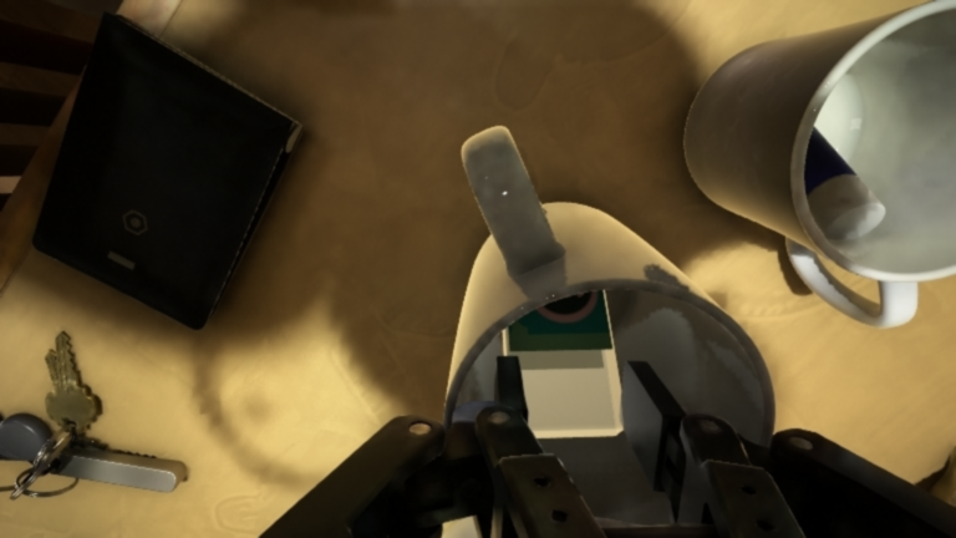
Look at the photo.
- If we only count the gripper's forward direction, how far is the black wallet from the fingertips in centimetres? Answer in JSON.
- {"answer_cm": 7.5}
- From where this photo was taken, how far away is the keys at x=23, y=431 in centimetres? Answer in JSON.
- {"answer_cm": 28.0}
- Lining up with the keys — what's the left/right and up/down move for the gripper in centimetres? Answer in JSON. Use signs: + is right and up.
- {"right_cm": -27.5, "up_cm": -7.5}
